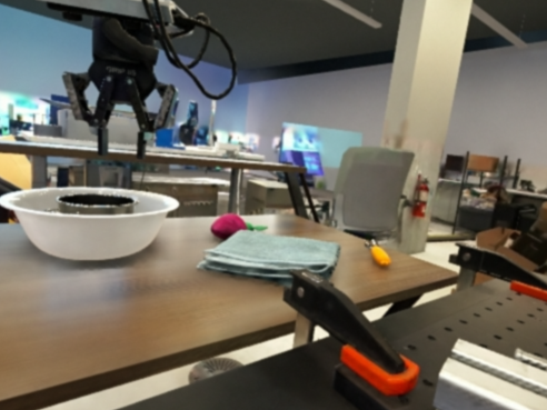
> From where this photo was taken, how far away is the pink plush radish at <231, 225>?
Looks like 57.4cm.
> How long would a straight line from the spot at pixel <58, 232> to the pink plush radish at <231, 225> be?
Just about 25.4cm.
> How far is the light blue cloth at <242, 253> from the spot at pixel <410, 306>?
About 34.5cm, straight-line.
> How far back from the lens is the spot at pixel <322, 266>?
Roughly 43.1cm.
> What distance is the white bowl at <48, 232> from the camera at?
The depth is 38.8cm.
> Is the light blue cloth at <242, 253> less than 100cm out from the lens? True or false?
true
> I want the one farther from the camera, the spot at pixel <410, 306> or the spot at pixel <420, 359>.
The spot at pixel <410, 306>.
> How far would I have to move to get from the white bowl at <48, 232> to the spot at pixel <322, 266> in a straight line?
roughly 32.4cm
